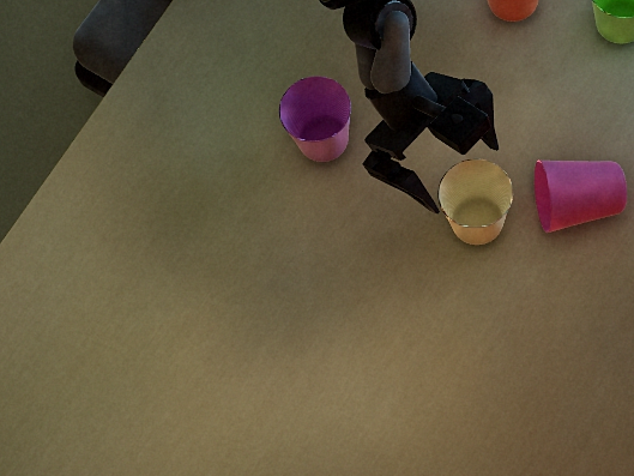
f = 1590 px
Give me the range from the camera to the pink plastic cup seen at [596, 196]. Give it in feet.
Somewhere near 5.4 feet.
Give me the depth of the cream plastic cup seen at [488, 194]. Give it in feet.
The depth is 5.6 feet.
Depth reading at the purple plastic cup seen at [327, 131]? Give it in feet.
It's roughly 5.9 feet from the lens.
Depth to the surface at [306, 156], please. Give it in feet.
5.8 feet.
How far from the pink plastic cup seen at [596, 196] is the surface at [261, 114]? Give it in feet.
Just about 1.3 feet.
